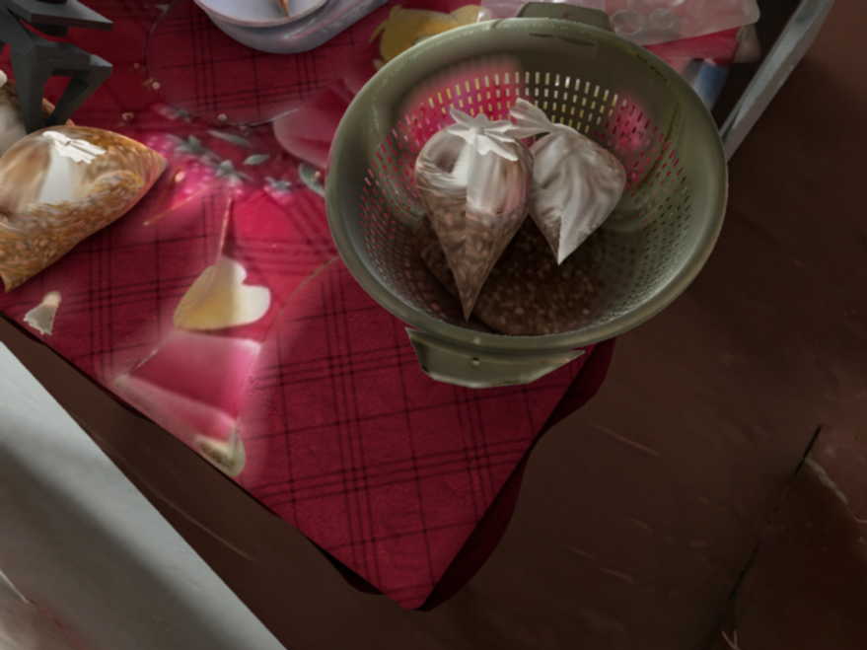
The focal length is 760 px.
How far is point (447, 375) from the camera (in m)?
0.44
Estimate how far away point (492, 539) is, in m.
0.59
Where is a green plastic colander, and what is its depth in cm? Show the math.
Location: (563, 43)
Endpoints: (354, 277), (697, 94)
Apparent size = √((697 − 354)² + (277 − 94)²) = 389 px
Real size ≈ 26.2 cm
Depth = focal length × real size ÷ apparent size = 760 × 26.2 ÷ 389 = 51.2 cm
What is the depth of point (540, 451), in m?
1.26
